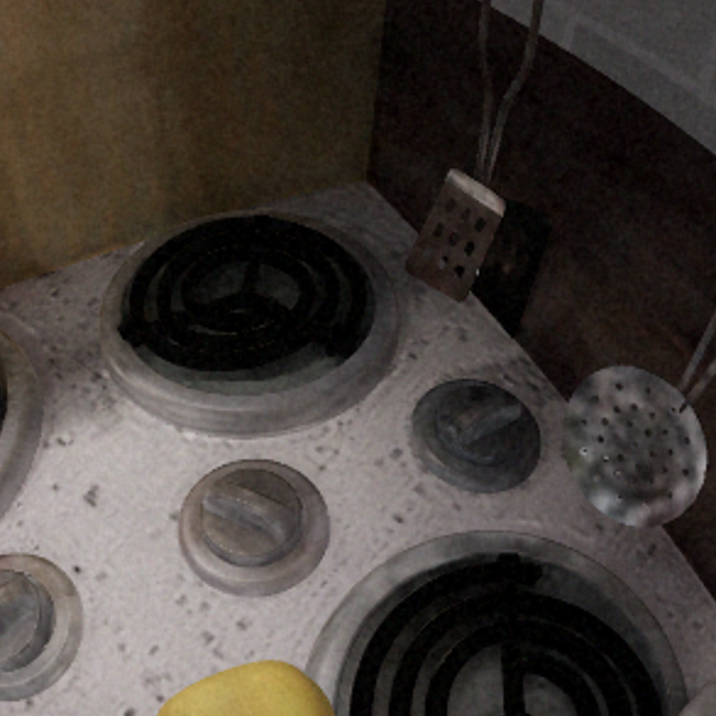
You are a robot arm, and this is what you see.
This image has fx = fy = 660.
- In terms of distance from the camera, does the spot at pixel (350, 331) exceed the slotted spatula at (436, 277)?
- yes
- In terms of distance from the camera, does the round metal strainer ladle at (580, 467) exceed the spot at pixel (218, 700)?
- yes
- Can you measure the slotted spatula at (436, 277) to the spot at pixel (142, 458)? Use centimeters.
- 12.8 cm
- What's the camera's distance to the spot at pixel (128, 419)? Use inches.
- 9.9 in
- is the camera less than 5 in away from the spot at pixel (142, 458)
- no
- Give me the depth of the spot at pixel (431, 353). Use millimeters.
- 290 mm
